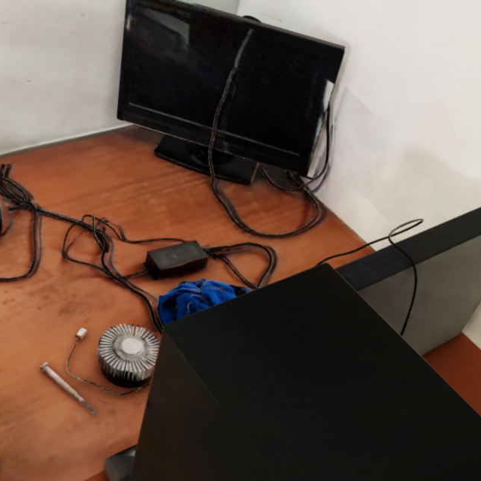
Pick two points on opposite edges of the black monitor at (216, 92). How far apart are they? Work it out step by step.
Real size: about 40.5 cm
Opposite edges: (121, 65), (329, 124)
Apparent size = sqrt((329 - 121)^2 + (124 - 65)^2) = 216 px
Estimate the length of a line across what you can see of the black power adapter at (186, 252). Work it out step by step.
Real size: about 5.1 cm
Opposite edges: (184, 242), (191, 271)
Apparent size = sqrt((191 - 184)^2 + (271 - 242)^2) = 30 px
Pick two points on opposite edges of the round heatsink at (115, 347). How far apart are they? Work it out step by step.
Real size: about 10.1 cm
Opposite edges: (102, 389), (124, 323)
Apparent size = sqrt((124 - 102)^2 + (389 - 323)^2) = 70 px
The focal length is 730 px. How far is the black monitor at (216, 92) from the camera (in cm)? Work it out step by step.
Depth = focal length * real size / apparent size = 730 * 40.5 / 216 = 136.9 cm
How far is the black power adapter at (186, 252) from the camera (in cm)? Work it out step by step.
Depth = focal length * real size / apparent size = 730 * 5.1 / 30 = 124.1 cm
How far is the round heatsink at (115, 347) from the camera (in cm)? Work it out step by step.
Depth = focal length * real size / apparent size = 730 * 10.1 / 70 = 105.3 cm
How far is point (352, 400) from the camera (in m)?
0.672
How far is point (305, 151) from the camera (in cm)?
138.0
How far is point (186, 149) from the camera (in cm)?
146.9
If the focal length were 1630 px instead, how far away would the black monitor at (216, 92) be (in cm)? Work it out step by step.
Depth = focal length * real size / apparent size = 1630 * 40.5 / 216 = 305.6 cm
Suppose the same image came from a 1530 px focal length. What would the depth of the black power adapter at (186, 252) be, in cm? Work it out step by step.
Depth = focal length * real size / apparent size = 1530 * 5.1 / 30 = 260.1 cm
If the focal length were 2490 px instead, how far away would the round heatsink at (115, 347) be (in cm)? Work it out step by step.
Depth = focal length * real size / apparent size = 2490 * 10.1 / 70 = 359.3 cm
